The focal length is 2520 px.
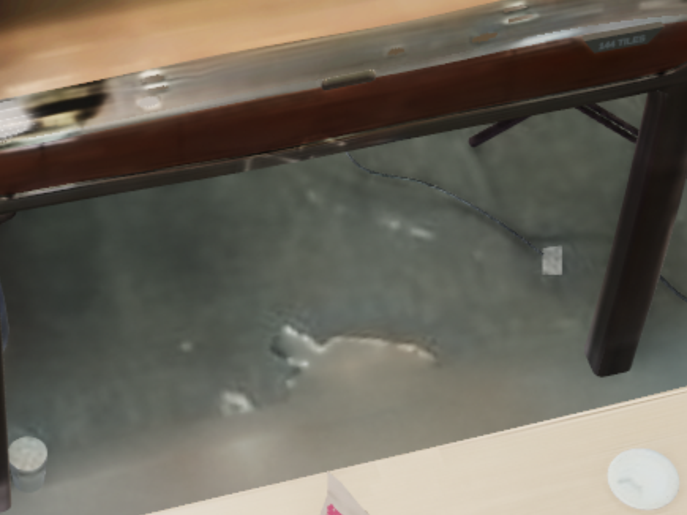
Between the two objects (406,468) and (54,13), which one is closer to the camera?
(406,468)

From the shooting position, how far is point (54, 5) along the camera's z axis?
296.0cm

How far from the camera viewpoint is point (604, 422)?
2.70m

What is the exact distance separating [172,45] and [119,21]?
0.07 metres

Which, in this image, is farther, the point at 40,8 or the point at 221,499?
the point at 40,8

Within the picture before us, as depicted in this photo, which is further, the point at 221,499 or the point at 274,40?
the point at 274,40

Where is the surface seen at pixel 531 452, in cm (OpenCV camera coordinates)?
(19.9, 20.7, 267.5)

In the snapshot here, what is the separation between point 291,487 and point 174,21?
629mm

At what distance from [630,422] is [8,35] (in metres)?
0.85

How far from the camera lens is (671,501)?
2651 mm

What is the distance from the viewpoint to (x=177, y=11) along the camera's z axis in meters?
2.97

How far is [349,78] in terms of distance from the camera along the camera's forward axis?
2.91 meters

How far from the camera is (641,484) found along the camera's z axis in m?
2.66

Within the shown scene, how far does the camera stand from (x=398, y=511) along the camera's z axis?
262.2cm

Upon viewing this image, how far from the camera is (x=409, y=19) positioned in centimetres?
298.4

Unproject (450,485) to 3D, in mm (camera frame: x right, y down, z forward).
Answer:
(112, 239, 2644)

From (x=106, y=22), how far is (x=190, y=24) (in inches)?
3.86

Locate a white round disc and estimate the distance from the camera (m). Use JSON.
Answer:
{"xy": [634, 482], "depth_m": 2.658}
